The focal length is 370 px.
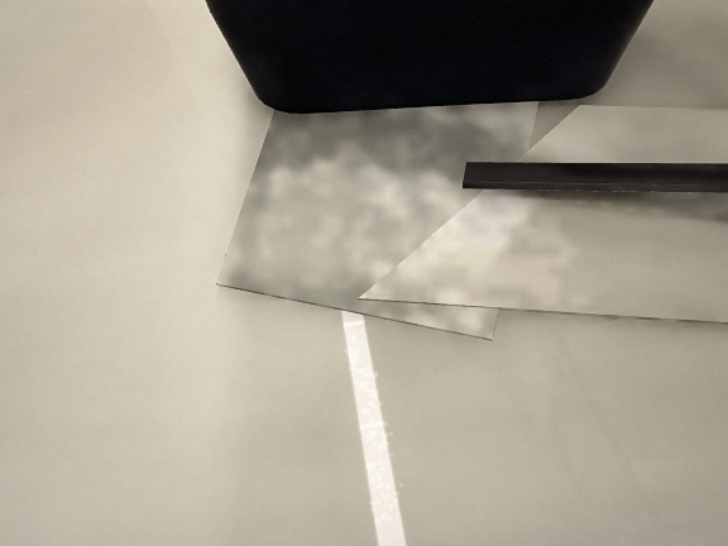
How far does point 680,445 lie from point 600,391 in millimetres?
17

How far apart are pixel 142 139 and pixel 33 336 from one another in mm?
74

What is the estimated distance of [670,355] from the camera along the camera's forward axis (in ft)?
0.272

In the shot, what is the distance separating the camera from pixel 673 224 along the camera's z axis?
0.323 feet

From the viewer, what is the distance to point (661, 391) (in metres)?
0.079

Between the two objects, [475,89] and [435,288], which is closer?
[435,288]

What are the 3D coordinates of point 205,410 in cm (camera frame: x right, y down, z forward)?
(-3.6, 3.1, 8.6)

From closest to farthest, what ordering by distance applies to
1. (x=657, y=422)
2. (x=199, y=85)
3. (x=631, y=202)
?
(x=657, y=422), (x=631, y=202), (x=199, y=85)

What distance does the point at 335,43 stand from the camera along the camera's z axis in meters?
0.109

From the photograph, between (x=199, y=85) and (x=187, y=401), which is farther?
(x=199, y=85)

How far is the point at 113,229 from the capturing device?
0.377 feet

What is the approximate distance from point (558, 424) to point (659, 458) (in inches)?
0.80

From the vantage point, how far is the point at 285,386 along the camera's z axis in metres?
0.087

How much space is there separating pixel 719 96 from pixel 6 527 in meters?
0.237

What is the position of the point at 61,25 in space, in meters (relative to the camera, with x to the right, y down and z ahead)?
(-0.143, -0.117, 0.181)

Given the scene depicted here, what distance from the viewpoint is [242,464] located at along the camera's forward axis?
0.079 meters

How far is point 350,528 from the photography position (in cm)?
7.2
